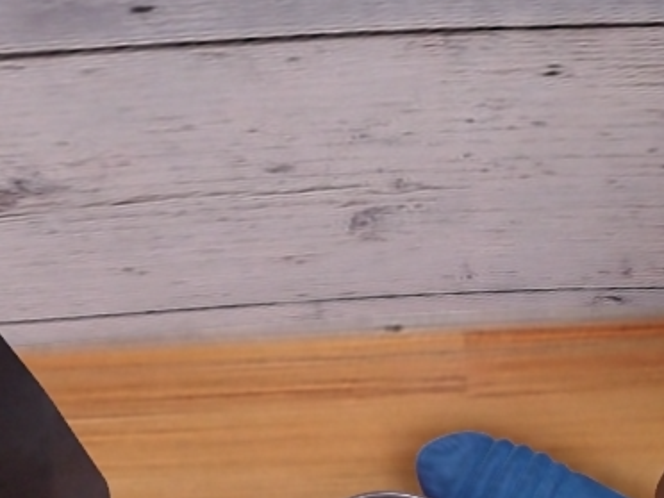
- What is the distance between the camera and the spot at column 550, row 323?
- 32.7cm
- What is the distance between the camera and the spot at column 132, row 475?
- 31.5cm
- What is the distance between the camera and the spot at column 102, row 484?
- 9.2cm
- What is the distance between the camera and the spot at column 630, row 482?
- 30.8cm
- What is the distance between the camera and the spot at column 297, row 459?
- 31.5cm
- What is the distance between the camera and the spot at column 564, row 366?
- 32.2cm
